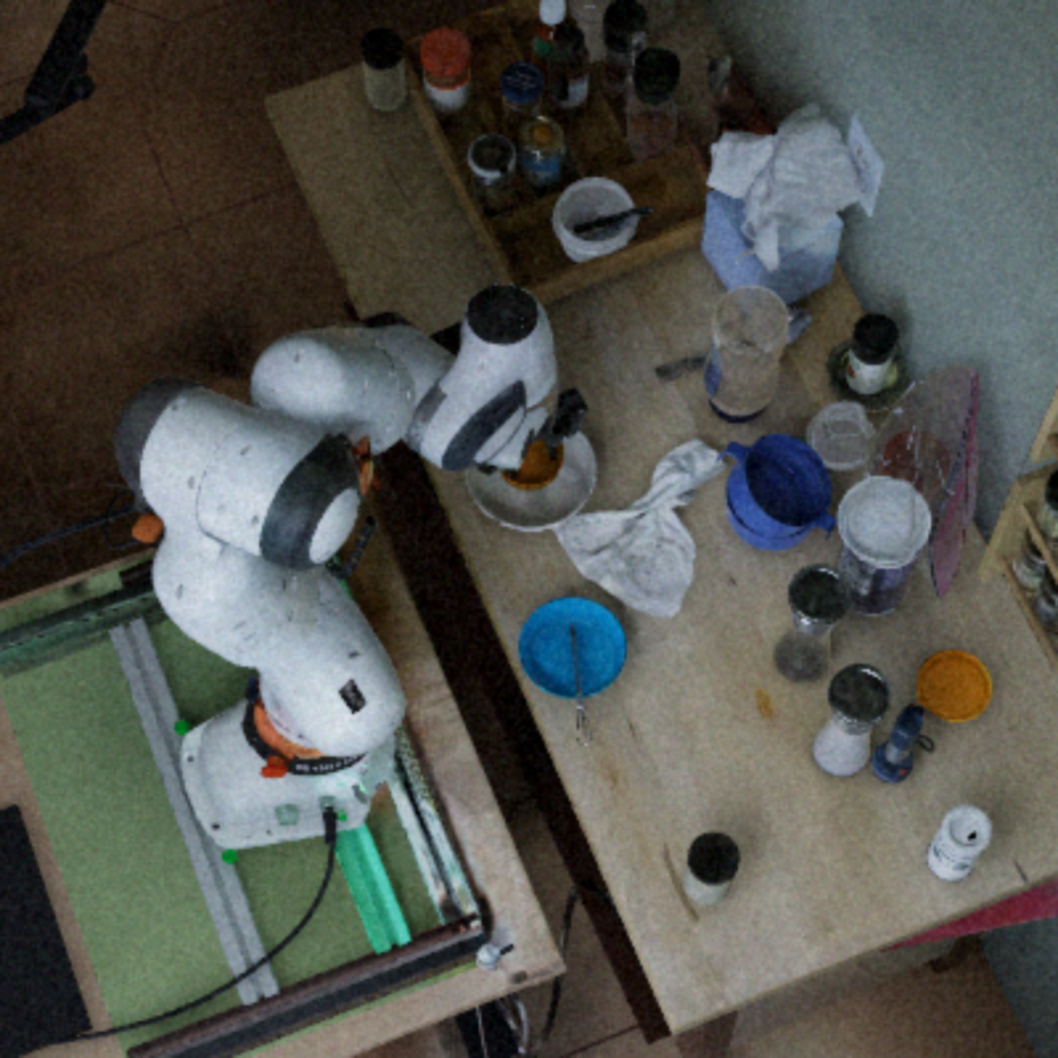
Would you say the white lidded container near (897, 517) is wider than 5cm?
Yes
Looking at this photo, what's the depth of the salt grinder near (860, 689) in centimetres? Digits only.
250
